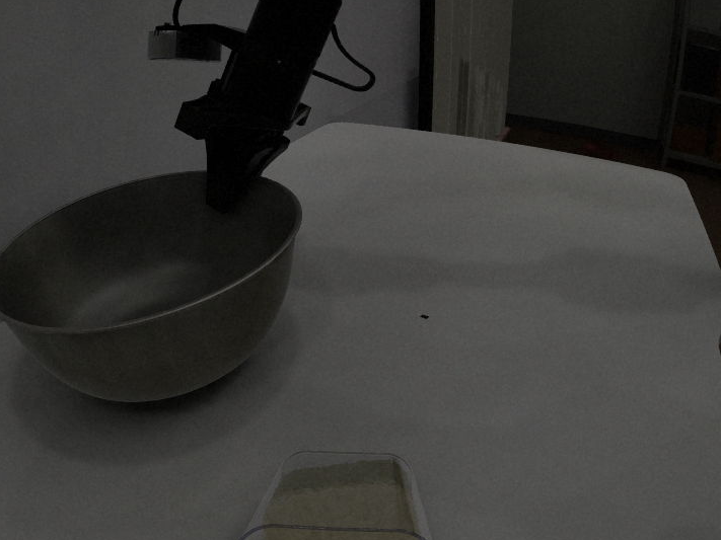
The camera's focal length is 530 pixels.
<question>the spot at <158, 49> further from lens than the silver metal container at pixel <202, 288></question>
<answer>No</answer>
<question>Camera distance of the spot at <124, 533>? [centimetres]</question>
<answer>23.2 cm</answer>
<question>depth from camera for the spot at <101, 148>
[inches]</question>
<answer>18.7 in</answer>
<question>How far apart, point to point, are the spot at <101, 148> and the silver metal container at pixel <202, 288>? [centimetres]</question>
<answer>19.5 cm</answer>
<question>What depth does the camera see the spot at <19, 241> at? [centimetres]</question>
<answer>33.3 cm</answer>
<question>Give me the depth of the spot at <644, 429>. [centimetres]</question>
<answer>29.1 cm</answer>
